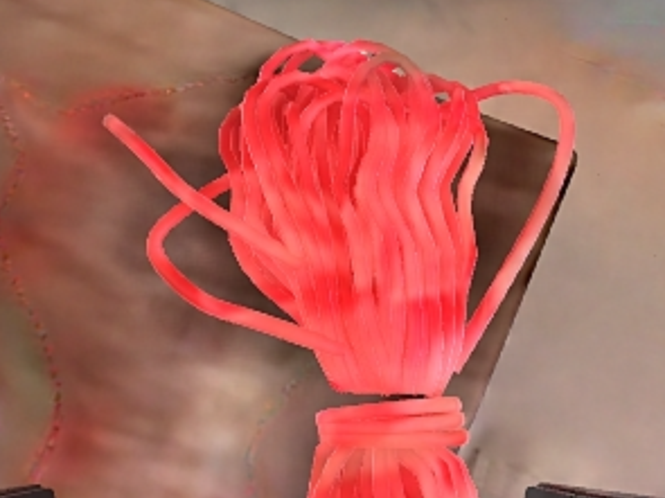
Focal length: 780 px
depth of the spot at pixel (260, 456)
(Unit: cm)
18.1 centimeters
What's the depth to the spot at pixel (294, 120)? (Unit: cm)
17.8 centimeters
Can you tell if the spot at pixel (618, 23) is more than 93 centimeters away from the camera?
no
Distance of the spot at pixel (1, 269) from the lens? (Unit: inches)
7.6 inches
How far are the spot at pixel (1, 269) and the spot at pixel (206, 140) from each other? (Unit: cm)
6.0 centimeters
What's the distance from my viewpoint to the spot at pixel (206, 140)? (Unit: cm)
20.3 centimeters
